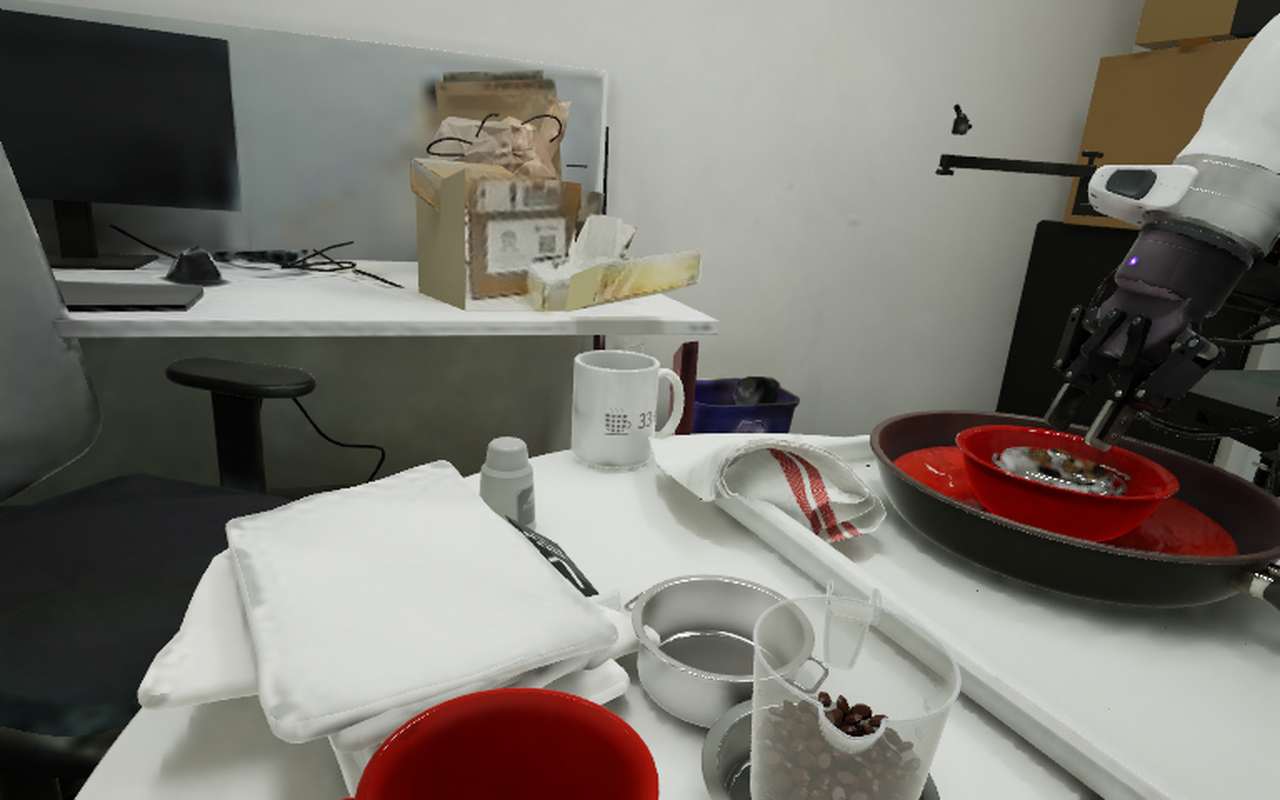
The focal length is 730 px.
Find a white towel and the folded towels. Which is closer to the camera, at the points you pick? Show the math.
White towel: pixel (747, 467), depth: about 58.4 cm
Folded towels: pixel (414, 570), depth: about 37.0 cm
Depths: 37.0 < 58.4
Closer to the camera: folded towels
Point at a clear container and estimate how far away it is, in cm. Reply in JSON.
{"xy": [800, 662], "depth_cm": 34.6}
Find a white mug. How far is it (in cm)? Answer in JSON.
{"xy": [622, 427], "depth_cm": 68.4}
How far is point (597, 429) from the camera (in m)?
0.686
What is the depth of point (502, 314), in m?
1.342
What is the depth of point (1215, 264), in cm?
53.5
